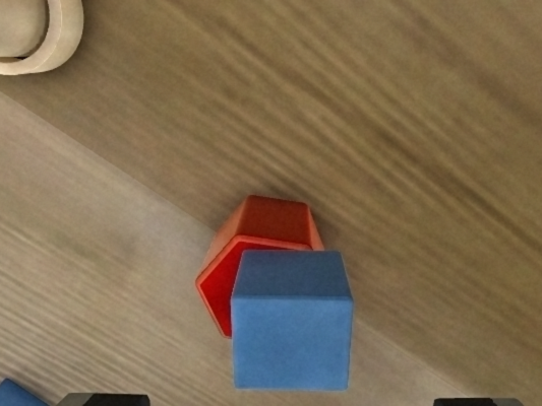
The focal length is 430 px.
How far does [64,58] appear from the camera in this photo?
0.484ft

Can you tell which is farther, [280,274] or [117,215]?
[117,215]

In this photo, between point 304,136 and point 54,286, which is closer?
point 304,136

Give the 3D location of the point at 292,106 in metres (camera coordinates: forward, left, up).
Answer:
(0.152, -0.008, 0.034)

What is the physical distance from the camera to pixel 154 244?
0.569 feet

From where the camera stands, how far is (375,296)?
176mm

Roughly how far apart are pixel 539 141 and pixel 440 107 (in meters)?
0.04

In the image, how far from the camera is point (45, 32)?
138 mm

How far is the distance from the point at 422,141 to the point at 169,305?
4.75 inches

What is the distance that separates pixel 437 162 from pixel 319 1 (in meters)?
0.07

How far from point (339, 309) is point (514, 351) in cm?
12.6

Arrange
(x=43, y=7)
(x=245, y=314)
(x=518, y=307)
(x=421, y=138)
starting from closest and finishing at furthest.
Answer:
1. (x=245, y=314)
2. (x=43, y=7)
3. (x=421, y=138)
4. (x=518, y=307)

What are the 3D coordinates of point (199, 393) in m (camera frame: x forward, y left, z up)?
(0.198, 0.032, -0.087)

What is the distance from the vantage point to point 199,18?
14.4 cm

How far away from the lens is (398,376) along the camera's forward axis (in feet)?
0.62

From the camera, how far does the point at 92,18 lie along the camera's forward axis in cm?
14.6

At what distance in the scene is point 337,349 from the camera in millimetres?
105
